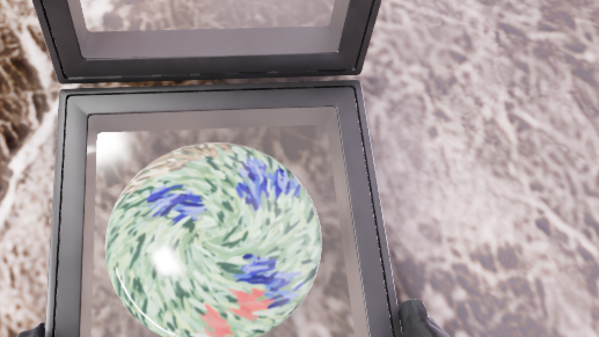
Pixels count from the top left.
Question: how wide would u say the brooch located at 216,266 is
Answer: 43 mm

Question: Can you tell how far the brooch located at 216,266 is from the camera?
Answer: 97 mm

